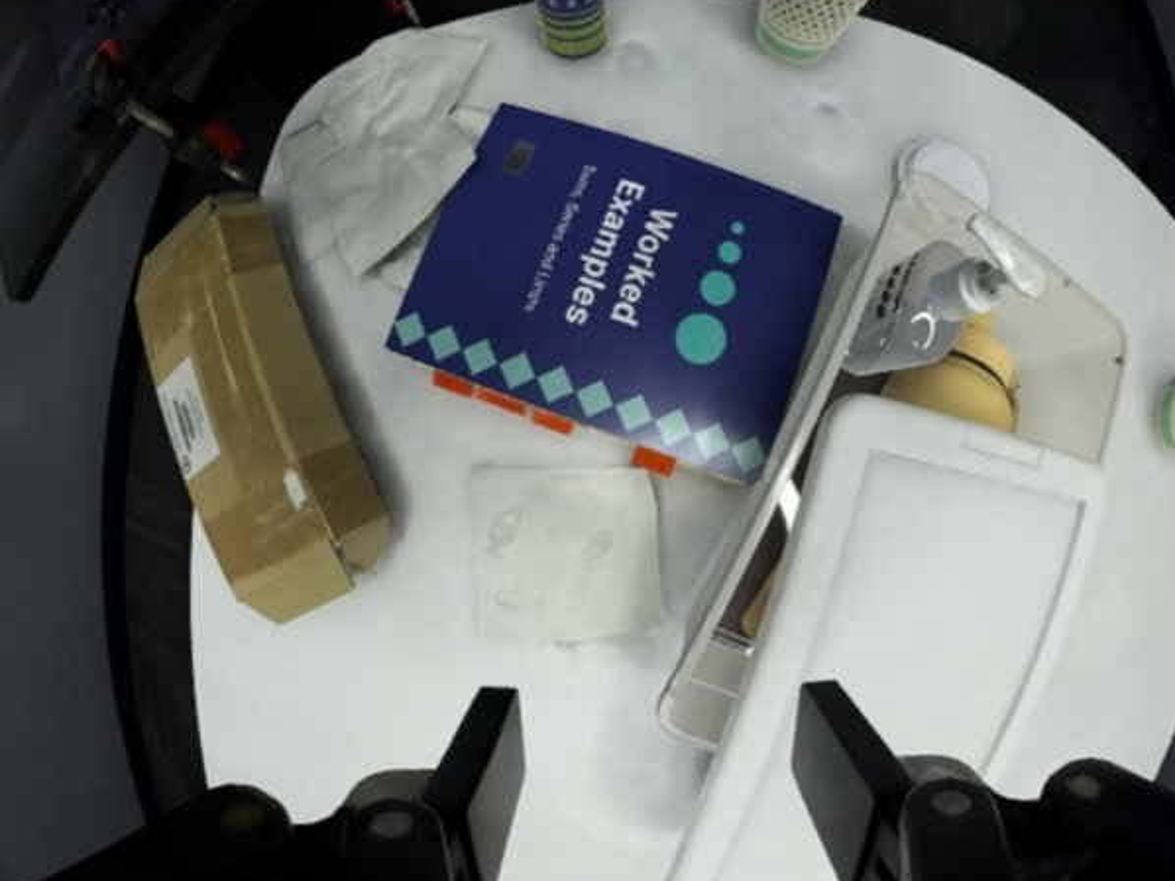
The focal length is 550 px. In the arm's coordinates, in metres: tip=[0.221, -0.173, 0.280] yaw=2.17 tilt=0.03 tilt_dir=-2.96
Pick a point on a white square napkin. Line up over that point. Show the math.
White square napkin: pixel (535, 575)
Where the gripper would land: (633, 509)
Error right in the picture ≈ -0.067 m
Error up in the picture ≈ -0.046 m
Picture right, in the arm's axes = (cos(yaw), sin(yaw)) = (cos(2.17), sin(2.17)) = (-0.564, 0.826)
Picture up, in the arm's axes = (-sin(yaw), cos(yaw)) = (-0.826, -0.564)
Move = error right × picture right + error up × picture up = -0.067 × (-0.564, 0.826) + (-0.046) × (-0.826, -0.564) = (0.076, -0.029) m
Target = tip + move = (0.221, -0.173) + (0.076, -0.029) = (0.297, -0.202) m
Length of the move = √(0.076² + (-0.029)²) = 0.081 m
Lined up before moving (within 0.02 m)? 0.081 ≥ 0.02, so no
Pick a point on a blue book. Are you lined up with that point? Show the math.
Blue book: pixel (553, 260)
Where the gripper would land: (633, 509)
Error right in the picture ≈ -0.049 m
Error up in the picture ≈ 0.153 m
Picture right, in the arm's axes = (cos(yaw), sin(yaw)) = (cos(2.17), sin(2.17)) = (-0.564, 0.826)
Picture up, in the arm's axes = (-sin(yaw), cos(yaw)) = (-0.826, -0.564)
Move = error right × picture right + error up × picture up = -0.049 × (-0.564, 0.826) + 0.153 × (-0.826, -0.564) = (-0.099, -0.127) m
Target = tip + move = (0.221, -0.173) + (-0.099, -0.127) = (0.122, -0.300) m
Length of the move = √((-0.099)² + (-0.127)²) = 0.161 m
Lined up (within 0.02 m)? 0.161 ≥ 0.02, so no
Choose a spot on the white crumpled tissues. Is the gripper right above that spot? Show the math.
White crumpled tissues: pixel (388, 134)
Where the gripper would land: (633, 509)
Error right in the picture ≈ -0.184 m
Error up in the picture ≈ 0.270 m
Picture right, in the arm's axes = (cos(yaw), sin(yaw)) = (cos(2.17), sin(2.17)) = (-0.564, 0.826)
Picture up, in the arm's axes = (-sin(yaw), cos(yaw)) = (-0.826, -0.564)
Move = error right × picture right + error up × picture up = -0.184 × (-0.564, 0.826) + 0.270 × (-0.826, -0.564) = (-0.119, -0.304) m
Target = tip + move = (0.221, -0.173) + (-0.119, -0.304) = (0.102, -0.477) m
Length of the move = √((-0.119)² + (-0.304)²) = 0.326 m
Lined up (within 0.02 m)? 0.326 ≥ 0.02, so no
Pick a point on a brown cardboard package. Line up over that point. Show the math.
Brown cardboard package: pixel (291, 421)
Where the gripper would land: (633, 509)
Error right in the picture ≈ -0.215 m
Error up in the picture ≈ 0.056 m
Picture right, in the arm's axes = (cos(yaw), sin(yaw)) = (cos(2.17), sin(2.17)) = (-0.564, 0.826)
Picture up, in the arm's axes = (-sin(yaw), cos(yaw)) = (-0.826, -0.564)
Move = error right × picture right + error up × picture up = -0.215 × (-0.564, 0.826) + 0.056 × (-0.826, -0.564) = (0.075, -0.209) m
Target = tip + move = (0.221, -0.173) + (0.075, -0.209) = (0.296, -0.382) m
Length of the move = √(0.075² + (-0.209)²) = 0.222 m
Lined up before moving (within 0.02 m)? 0.222 ≥ 0.02, so no
